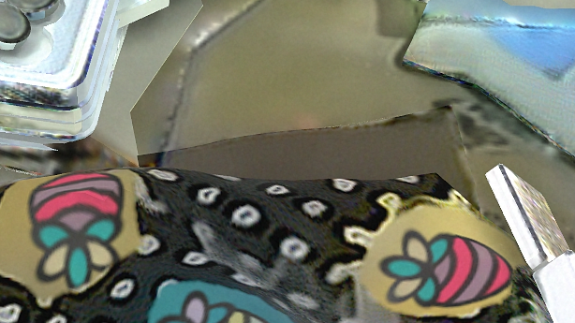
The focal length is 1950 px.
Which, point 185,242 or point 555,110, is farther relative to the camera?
point 555,110

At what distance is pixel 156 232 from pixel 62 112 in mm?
35

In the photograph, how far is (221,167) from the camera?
16.39 inches

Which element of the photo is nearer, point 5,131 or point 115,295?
point 115,295

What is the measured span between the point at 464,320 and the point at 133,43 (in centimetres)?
10.5

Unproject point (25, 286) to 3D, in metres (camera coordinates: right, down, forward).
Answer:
(-0.051, 0.025, 0.382)

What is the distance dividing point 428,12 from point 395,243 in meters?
0.07

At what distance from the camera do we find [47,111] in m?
0.40

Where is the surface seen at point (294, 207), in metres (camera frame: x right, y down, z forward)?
(0.001, 0.009, 0.394)

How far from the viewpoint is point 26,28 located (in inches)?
15.91

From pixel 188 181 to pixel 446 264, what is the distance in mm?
54

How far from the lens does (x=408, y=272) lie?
39.3cm

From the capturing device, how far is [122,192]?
38.6 centimetres

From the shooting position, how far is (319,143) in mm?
423

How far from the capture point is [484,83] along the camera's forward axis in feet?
1.44

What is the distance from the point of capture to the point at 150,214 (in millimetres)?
387

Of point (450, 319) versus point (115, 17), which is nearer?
point (450, 319)

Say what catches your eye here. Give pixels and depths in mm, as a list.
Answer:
- white case (574,284): 377 mm
